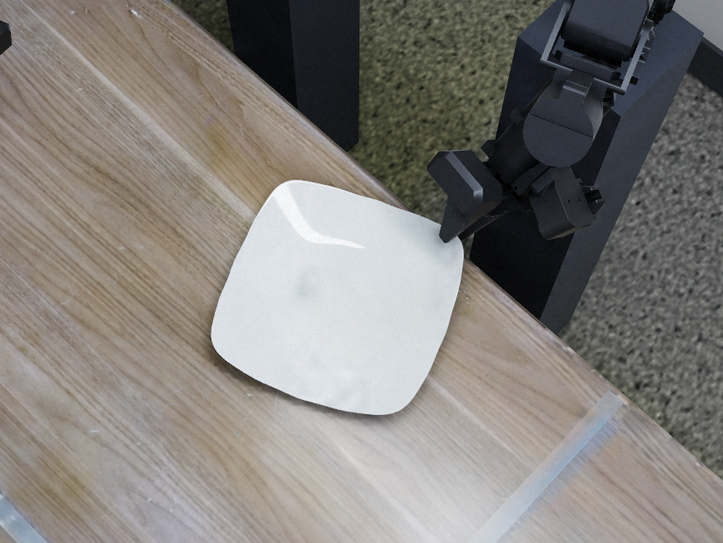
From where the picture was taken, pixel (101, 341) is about 1.2 m away.
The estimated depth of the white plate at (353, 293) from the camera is 1.2 m.
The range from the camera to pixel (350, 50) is 1.9 m.
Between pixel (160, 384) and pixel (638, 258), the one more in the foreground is pixel (160, 384).
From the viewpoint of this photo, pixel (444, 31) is 2.3 m away.
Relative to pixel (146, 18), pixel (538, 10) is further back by 1.0 m.
